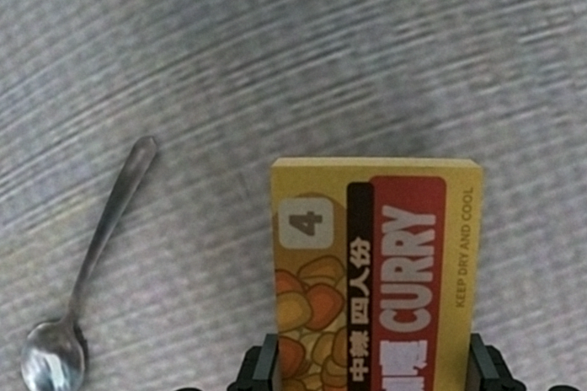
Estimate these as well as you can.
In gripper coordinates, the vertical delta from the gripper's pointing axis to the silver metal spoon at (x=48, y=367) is 44 millimeters down.
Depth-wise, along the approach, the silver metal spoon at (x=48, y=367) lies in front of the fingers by 54 millimeters.
